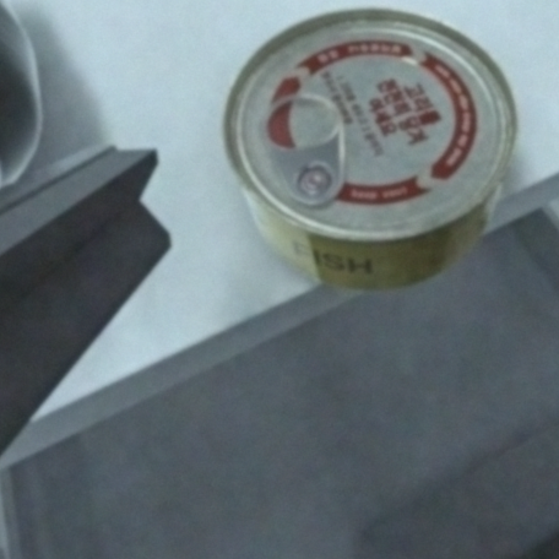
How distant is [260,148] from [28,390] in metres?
0.085

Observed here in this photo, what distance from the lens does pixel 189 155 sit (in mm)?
181

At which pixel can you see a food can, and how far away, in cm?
(413, 97), 14.1 cm

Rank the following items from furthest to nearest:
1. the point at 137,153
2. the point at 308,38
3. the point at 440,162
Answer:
the point at 308,38
the point at 440,162
the point at 137,153

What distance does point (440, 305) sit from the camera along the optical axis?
3.138 feet

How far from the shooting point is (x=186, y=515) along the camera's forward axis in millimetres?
916

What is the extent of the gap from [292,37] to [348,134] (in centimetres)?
3.8

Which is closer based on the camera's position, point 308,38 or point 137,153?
point 137,153

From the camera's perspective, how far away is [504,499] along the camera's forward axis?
2.634 ft

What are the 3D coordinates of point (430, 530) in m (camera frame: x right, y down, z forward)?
(0.212, 0.326, 0.809)

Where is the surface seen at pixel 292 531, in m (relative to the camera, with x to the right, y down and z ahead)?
(0.032, 0.338, 0.881)

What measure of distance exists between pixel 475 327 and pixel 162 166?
0.844 metres

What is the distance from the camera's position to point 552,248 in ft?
3.139

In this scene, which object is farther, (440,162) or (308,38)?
(308,38)

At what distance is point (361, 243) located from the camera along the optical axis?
125 mm

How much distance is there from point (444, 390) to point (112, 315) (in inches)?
34.70

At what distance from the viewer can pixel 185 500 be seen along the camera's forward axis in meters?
0.923

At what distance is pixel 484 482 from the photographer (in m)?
0.815
